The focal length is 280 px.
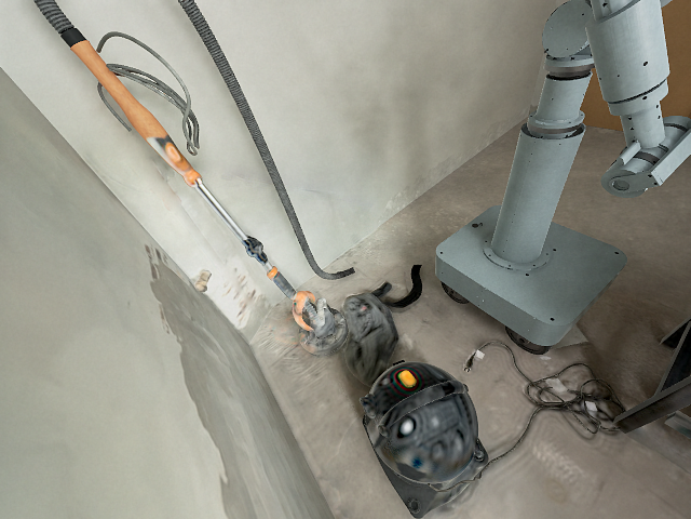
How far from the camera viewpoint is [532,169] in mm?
871

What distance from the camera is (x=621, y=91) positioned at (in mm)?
429

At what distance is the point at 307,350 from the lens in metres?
1.400

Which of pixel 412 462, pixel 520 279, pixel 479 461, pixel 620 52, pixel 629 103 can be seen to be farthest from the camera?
pixel 520 279

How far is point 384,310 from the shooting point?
146.9 cm

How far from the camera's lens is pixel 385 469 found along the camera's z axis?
3.201 ft

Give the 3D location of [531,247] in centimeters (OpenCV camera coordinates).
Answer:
(70.4, -4.7, 106.0)

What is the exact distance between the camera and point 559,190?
2.988 ft

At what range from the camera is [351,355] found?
130.7cm

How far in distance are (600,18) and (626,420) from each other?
3.840 ft

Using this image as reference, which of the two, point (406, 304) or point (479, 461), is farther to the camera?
point (406, 304)

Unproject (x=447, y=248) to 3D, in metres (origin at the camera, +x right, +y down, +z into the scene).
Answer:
(0.461, -0.051, 1.267)

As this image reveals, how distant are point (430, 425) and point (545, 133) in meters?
0.866

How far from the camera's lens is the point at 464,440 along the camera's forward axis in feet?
2.358

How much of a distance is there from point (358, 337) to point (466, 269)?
0.595 m

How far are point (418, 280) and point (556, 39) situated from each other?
1.115 metres

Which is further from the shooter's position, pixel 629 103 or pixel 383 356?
pixel 383 356
